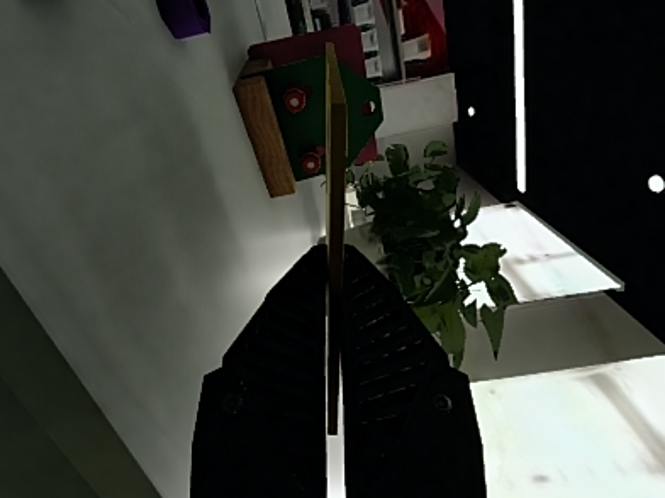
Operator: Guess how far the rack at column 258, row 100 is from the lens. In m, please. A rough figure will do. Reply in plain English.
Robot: The distance between the lens and the rack at column 258, row 100 is 0.35 metres.
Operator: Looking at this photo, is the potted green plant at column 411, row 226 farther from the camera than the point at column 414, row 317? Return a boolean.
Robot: True
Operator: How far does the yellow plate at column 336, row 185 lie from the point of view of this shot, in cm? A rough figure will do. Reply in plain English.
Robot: Relative to the camera, the yellow plate at column 336, row 185 sits at a depth of 9 centimetres.
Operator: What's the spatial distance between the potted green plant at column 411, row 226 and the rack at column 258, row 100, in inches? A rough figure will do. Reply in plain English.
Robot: Straight-line distance, the potted green plant at column 411, row 226 to the rack at column 258, row 100: 16 inches.
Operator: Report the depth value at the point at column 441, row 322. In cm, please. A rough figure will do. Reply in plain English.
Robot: The distance between the lens and the point at column 441, row 322 is 74 centimetres.
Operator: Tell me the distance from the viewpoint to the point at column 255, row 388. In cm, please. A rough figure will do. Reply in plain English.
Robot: From the viewpoint of this photo, the point at column 255, row 388 is 9 centimetres away.
